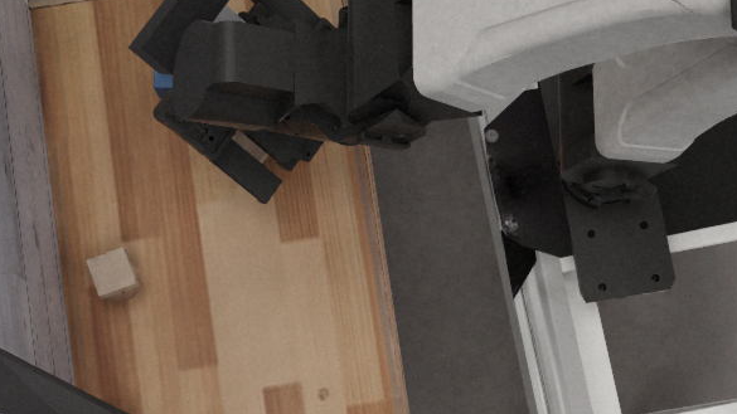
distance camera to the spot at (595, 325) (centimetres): 94.2
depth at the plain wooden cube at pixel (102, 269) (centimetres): 87.6
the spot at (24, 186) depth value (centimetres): 83.9
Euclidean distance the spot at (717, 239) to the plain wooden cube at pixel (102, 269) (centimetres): 45.6
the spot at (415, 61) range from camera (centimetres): 62.9
